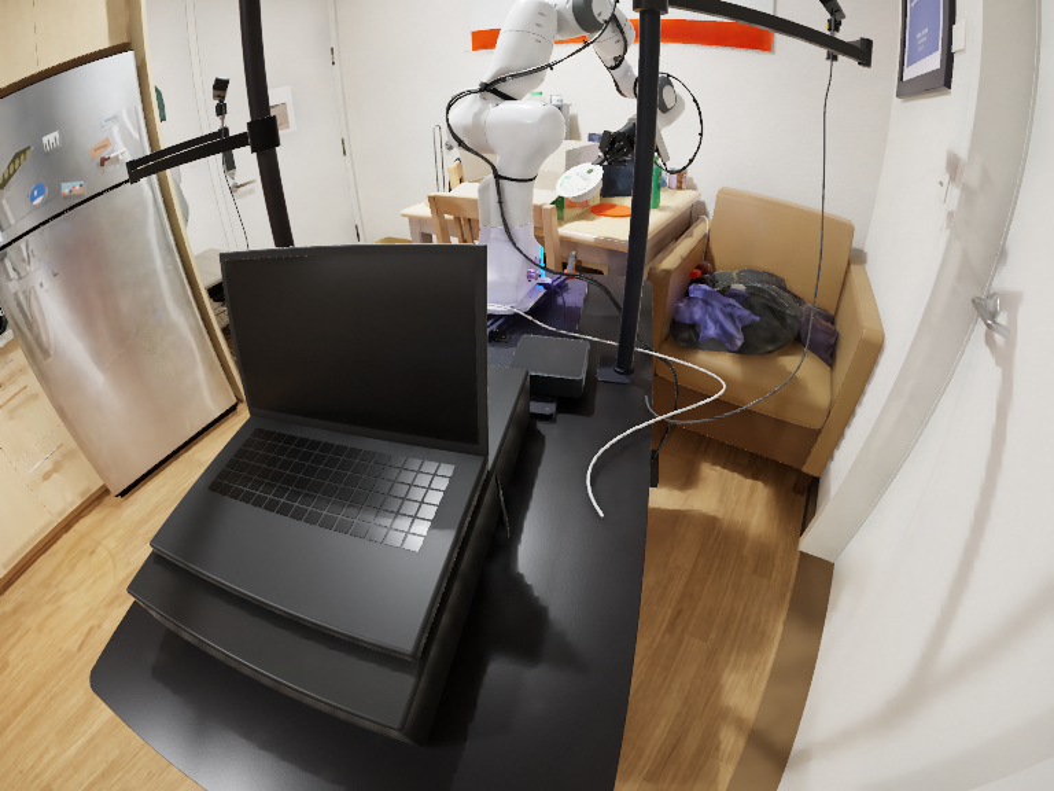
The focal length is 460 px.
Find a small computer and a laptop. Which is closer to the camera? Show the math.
Small computer: pixel (551, 354), depth ~ 73.5 cm
Laptop: pixel (379, 497), depth ~ 43.5 cm
Depths: 43.5 < 73.5
Closer: laptop
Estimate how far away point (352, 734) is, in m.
0.329
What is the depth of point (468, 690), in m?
0.375
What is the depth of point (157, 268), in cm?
133.2
